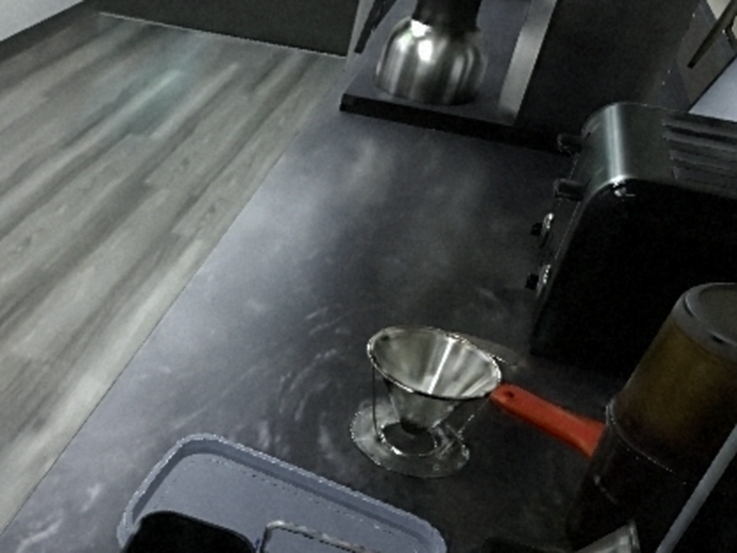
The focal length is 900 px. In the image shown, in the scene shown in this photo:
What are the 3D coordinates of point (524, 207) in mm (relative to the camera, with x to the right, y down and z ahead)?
(184, -81, 1330)

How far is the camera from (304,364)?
2.873 ft

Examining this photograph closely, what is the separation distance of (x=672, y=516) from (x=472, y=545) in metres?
0.133

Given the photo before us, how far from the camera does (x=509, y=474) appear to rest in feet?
2.621

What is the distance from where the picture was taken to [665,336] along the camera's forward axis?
663mm

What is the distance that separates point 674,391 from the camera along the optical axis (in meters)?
0.647

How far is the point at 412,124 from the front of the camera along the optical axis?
1546mm

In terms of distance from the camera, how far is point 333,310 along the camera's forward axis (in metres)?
0.980

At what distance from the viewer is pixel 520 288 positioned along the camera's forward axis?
3.650 feet

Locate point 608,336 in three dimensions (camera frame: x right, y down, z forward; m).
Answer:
(0.213, 0.066, 0.958)

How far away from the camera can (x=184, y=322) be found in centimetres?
89.5
